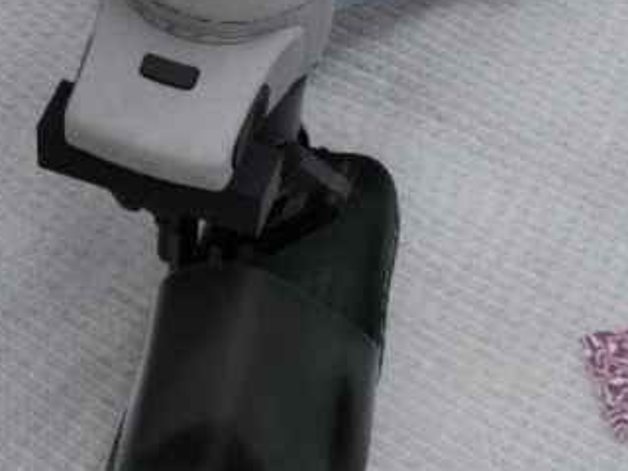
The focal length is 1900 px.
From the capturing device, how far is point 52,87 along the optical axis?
99.3 centimetres

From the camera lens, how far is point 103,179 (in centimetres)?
72.2

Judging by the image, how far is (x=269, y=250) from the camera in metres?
0.84

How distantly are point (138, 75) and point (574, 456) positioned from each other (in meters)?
0.32

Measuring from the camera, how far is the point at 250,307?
807 millimetres

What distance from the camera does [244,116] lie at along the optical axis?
687 mm

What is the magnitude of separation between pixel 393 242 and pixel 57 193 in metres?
0.18

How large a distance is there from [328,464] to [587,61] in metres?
0.33

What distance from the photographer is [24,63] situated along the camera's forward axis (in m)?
1.00

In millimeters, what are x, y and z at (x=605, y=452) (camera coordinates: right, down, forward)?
(137, 102, 898)

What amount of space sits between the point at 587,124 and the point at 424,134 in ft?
0.29

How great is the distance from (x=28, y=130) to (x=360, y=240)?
0.623 feet

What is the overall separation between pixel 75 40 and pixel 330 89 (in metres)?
0.14

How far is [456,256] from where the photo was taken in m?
0.95

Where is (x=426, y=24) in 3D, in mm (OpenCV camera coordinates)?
(62, -115, 1042)

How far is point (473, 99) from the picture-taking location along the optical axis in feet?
3.33

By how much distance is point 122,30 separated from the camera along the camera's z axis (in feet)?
2.29

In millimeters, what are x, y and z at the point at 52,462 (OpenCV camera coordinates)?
(-120, 104, 867)
